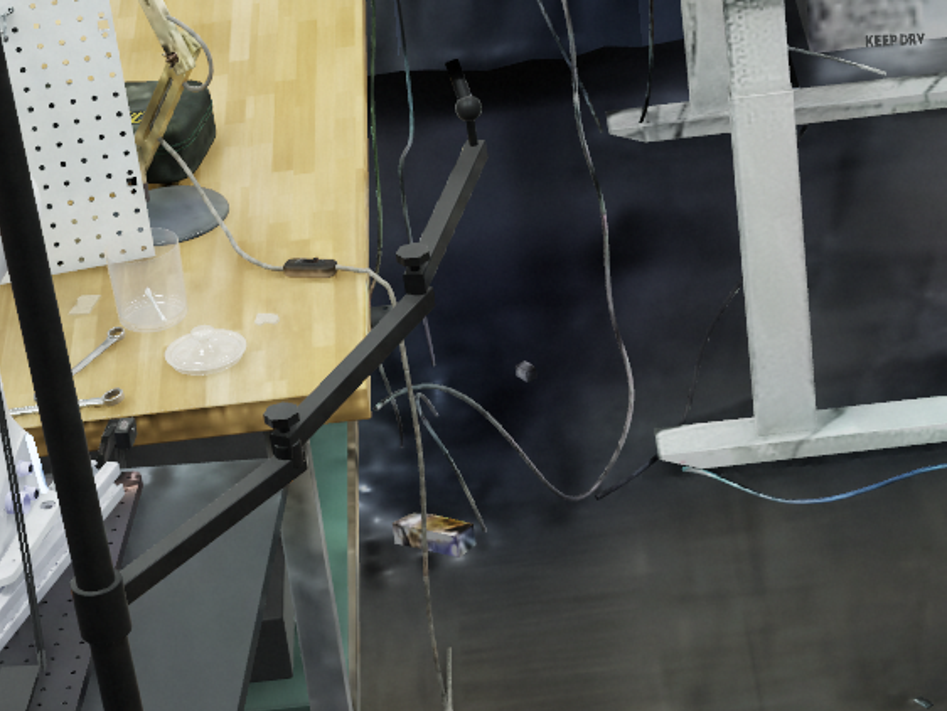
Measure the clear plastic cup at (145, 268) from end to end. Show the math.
Actual span ≈ 12.6 cm
Opposite edges: (137, 229), (158, 331)
Span in the image = √((158 - 137)² + (331 - 229)²) = 104 px
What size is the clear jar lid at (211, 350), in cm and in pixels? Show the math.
Actual span ≈ 9.3 cm
Opposite edges: (165, 350), (244, 350)
Span in the image = 244 - 165 = 79 px
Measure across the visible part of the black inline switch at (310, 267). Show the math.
Actual span ≈ 6.3 cm
Opposite edges: (283, 267), (335, 267)
Span in the image = 335 - 283 = 52 px
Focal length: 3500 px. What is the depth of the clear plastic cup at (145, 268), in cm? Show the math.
Distance = focal length · actual span / span in the image = 3500 · 12.6 / 104 = 424.0 cm
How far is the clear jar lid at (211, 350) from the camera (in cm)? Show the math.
Distance = focal length · actual span / span in the image = 3500 · 9.3 / 79 = 412.0 cm
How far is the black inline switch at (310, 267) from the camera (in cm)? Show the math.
Distance = focal length · actual span / span in the image = 3500 · 6.3 / 52 = 424.0 cm
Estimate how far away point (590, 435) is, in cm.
517.1
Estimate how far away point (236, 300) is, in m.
4.085
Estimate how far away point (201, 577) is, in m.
3.510
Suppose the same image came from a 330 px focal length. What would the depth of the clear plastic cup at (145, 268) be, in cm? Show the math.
Distance = focal length · actual span / span in the image = 330 · 12.6 / 104 = 40.0 cm
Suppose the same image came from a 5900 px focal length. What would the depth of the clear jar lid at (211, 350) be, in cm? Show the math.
Distance = focal length · actual span / span in the image = 5900 · 9.3 / 79 = 694.6 cm
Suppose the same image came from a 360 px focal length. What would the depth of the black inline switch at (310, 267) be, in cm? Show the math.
Distance = focal length · actual span / span in the image = 360 · 6.3 / 52 = 43.6 cm
